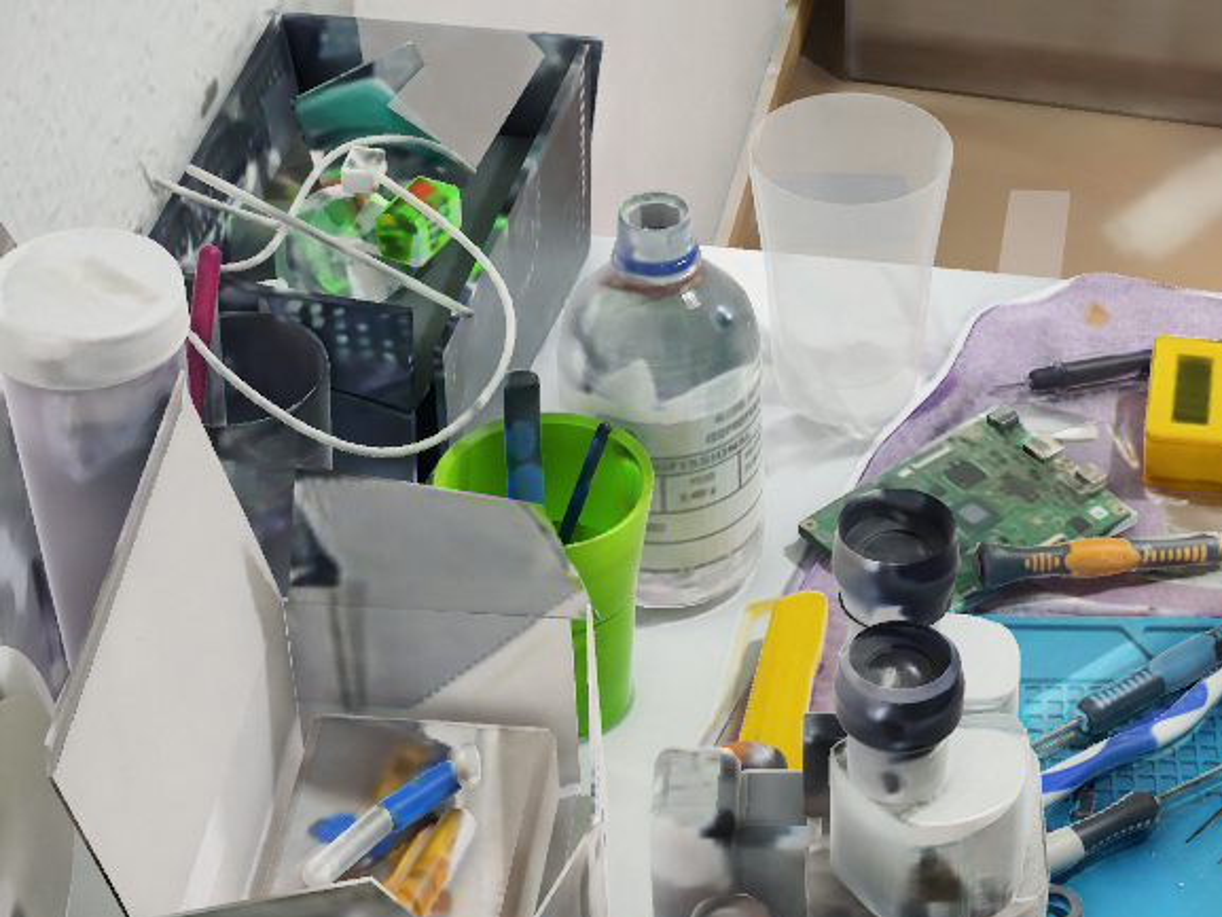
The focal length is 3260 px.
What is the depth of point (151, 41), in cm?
125.9
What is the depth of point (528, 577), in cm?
111.9
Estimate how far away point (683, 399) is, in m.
1.188
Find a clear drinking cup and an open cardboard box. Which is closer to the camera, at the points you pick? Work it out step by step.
Clear drinking cup: pixel (824, 210), depth ≈ 126.2 cm
Open cardboard box: pixel (428, 566), depth ≈ 111.8 cm
Compare the depths: 111.8 < 126.2
Closer: open cardboard box
